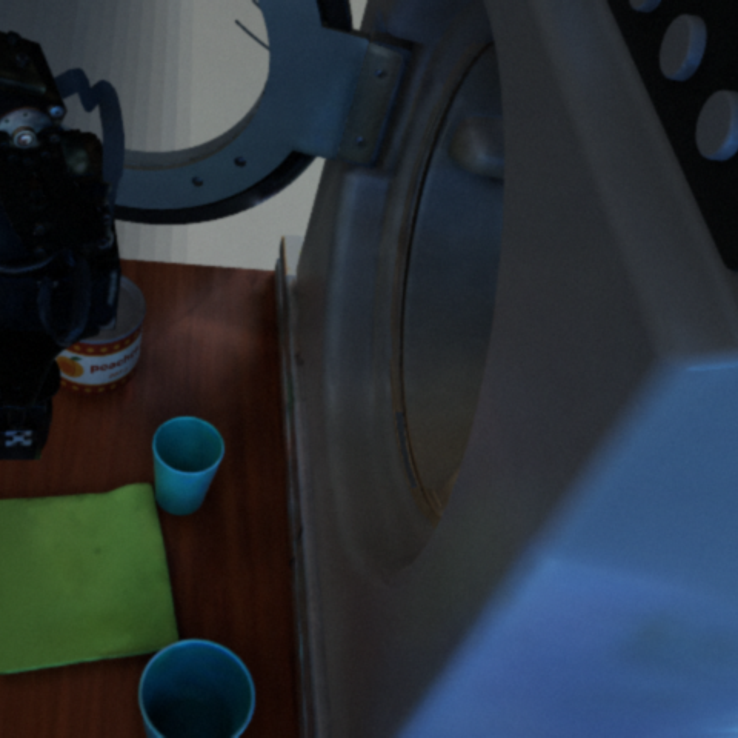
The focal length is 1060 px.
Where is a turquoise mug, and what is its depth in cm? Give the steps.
Pixel: (216, 701)
Endpoints: (138, 688), (255, 688)
Span in the image = 255 - 138 = 117 px
Physical span ≈ 5.8 cm
Depth = focal length * physical span / span in the image = 1060 * 5.8 / 117 = 52.5 cm
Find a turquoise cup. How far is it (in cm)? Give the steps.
Pixel: (185, 446)
Endpoints: (188, 417), (188, 515)
Span in the image = 515 - 417 = 98 px
Physical span ≈ 6.1 cm
Depth = focal length * physical span / span in the image = 1060 * 6.1 / 98 = 66.0 cm
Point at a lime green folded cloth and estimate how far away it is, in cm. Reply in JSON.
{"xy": [73, 577], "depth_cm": 60.0}
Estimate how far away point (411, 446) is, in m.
0.574
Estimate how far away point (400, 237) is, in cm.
60.6
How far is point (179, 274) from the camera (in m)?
0.779
